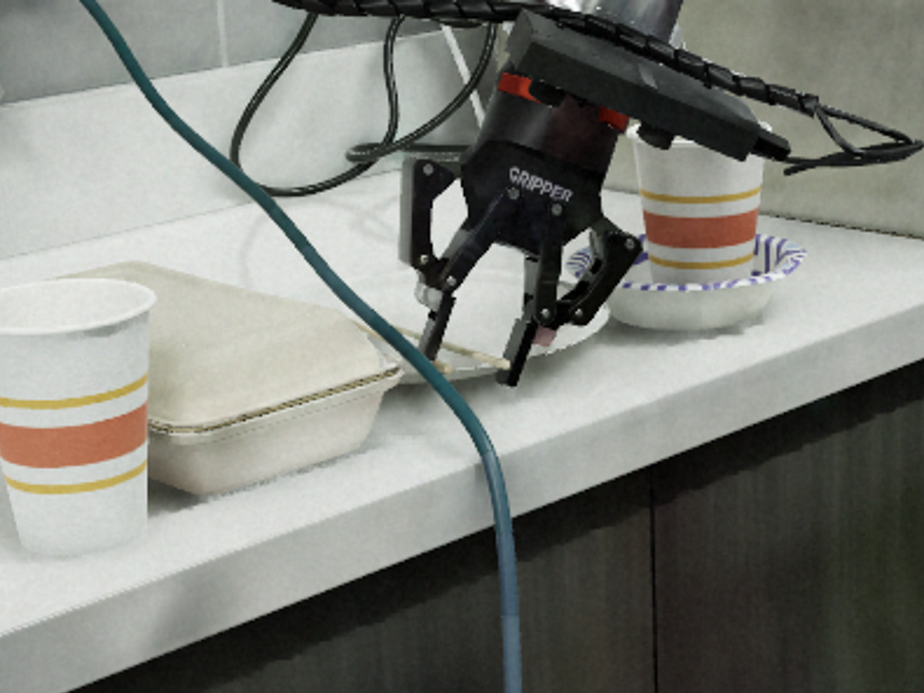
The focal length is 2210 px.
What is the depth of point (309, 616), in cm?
109.4
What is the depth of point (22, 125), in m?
1.581
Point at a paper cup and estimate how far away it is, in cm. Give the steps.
Position in the image: (45, 450)
Opposite edges: (74, 279), (74, 554)
Size in the image = 554 - 279 = 275 px
Actual size ≈ 13.4 cm
Distance from the camera = focal length × actual size / size in the image = 2210 × 13.4 / 275 = 107.7 cm
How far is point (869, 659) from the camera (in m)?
1.476
